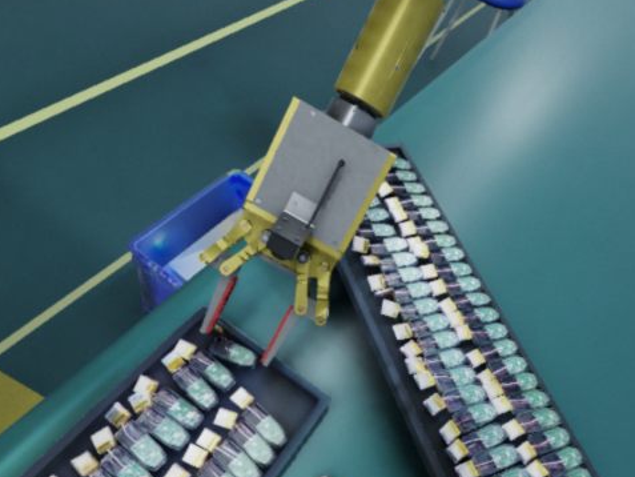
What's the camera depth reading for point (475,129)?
0.83 meters.
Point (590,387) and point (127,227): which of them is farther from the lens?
Point (127,227).
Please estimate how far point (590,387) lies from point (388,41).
0.46 meters.
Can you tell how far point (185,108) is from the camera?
2.00 meters.
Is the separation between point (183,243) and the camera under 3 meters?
Yes.
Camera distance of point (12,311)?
1.30 meters.
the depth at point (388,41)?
0.38 meters.
